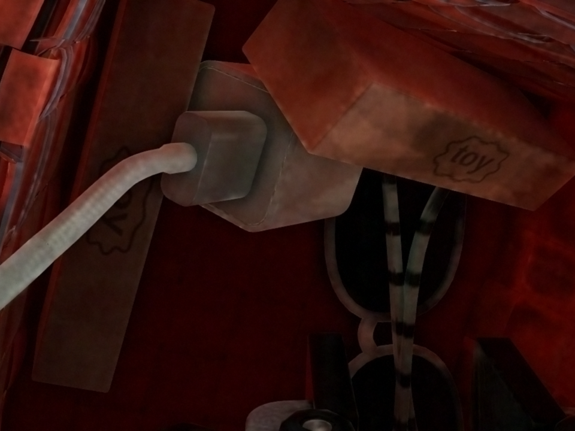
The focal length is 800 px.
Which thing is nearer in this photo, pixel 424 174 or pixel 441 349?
pixel 424 174

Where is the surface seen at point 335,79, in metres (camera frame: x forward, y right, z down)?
(0.115, 0.007, -0.019)

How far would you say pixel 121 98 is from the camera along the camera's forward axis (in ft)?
0.448

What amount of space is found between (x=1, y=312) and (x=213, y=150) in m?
0.046

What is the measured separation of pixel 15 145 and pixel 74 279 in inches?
2.37

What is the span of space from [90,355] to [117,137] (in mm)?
42

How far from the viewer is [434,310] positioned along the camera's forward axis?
0.199 m

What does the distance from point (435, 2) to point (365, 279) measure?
0.255ft

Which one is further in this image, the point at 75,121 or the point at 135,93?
the point at 75,121

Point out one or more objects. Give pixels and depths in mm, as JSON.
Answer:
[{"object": "white cable", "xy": [73, 218], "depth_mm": 87}, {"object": "block", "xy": [454, 111], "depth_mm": 128}]

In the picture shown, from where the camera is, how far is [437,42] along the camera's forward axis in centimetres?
17.0

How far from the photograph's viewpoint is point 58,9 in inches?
3.32

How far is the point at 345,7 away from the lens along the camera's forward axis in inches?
5.11

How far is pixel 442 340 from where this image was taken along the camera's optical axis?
0.203 m

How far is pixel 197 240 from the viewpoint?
0.175 m

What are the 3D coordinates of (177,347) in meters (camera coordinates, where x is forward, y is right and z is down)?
(0.182, -0.025, 0.030)

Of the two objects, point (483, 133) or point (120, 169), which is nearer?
point (120, 169)

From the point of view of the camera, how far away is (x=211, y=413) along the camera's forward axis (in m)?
0.190
